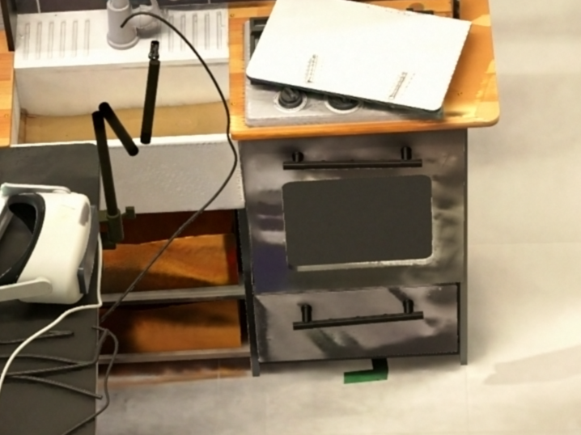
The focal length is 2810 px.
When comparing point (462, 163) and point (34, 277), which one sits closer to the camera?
point (34, 277)

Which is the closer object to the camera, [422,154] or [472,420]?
[422,154]

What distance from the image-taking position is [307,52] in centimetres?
415.0

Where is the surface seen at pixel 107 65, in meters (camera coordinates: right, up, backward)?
(-0.276, 0.228, -4.221)

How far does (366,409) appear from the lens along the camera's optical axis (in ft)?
14.70

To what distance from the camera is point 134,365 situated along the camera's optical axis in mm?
4564

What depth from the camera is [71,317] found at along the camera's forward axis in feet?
12.06

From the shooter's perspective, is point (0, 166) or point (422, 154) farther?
point (422, 154)

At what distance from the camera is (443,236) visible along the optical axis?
14.106 feet

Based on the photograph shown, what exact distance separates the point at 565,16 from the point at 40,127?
1209mm

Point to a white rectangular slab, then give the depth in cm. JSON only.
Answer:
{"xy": [285, 51], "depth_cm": 415.3}

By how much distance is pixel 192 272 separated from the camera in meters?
4.36

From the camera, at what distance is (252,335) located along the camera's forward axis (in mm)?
4461

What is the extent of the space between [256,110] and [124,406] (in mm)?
643

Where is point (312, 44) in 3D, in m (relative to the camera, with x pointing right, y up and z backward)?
(0.033, 0.257, -4.162)

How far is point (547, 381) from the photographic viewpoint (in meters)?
4.50

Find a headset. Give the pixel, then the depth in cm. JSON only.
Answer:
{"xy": [45, 264], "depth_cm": 362.6}

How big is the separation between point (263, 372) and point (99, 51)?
25.06 inches

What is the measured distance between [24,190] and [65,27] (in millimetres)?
596
